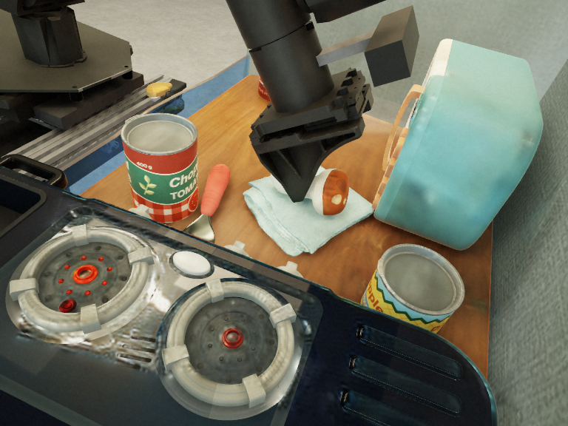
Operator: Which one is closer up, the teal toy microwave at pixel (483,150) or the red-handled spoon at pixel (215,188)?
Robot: teal toy microwave
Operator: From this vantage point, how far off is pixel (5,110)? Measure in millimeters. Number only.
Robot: 411
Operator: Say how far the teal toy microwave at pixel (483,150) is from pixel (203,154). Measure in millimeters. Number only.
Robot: 302
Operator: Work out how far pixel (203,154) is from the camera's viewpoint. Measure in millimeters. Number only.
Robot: 463
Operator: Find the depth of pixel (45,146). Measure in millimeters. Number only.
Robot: 419
